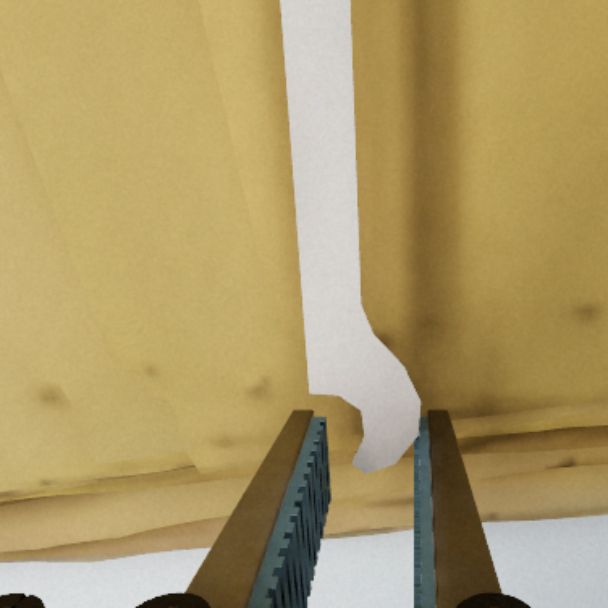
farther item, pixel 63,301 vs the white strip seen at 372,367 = pixel 63,301
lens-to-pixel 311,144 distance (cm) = 11
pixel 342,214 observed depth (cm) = 11
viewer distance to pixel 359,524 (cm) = 18
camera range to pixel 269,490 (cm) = 11
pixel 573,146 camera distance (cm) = 12
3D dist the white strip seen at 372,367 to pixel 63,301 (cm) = 8
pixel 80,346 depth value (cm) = 15
